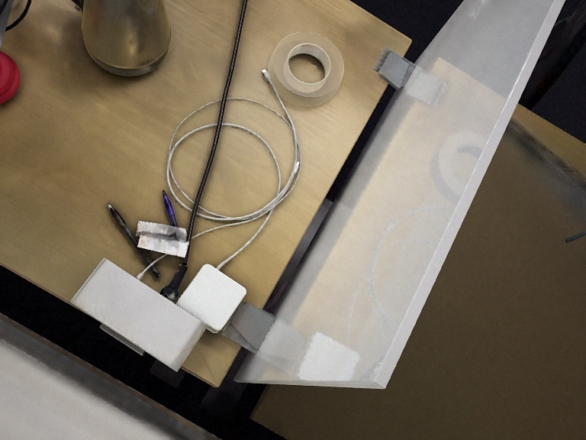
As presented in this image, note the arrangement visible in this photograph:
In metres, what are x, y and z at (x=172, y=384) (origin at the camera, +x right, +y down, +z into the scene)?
(-0.335, 0.459, 1.619)

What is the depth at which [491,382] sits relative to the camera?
3.203ft

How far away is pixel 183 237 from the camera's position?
2.976 ft

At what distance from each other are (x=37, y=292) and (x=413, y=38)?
152.6cm

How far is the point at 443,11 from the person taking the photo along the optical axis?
2185 mm

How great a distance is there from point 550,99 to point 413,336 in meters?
1.58

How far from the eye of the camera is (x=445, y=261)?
1015mm

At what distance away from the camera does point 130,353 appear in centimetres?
163.5

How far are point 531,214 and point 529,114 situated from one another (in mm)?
206

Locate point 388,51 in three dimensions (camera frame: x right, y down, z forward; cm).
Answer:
(18.1, -31.8, 109.7)

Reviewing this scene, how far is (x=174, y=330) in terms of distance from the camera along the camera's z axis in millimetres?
830

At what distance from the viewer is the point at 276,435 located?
166.4cm

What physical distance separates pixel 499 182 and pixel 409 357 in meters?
0.38

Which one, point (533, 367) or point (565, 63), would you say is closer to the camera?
point (533, 367)

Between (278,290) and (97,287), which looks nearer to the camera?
(97,287)

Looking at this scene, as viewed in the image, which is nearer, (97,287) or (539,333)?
(97,287)

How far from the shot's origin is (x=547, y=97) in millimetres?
2189
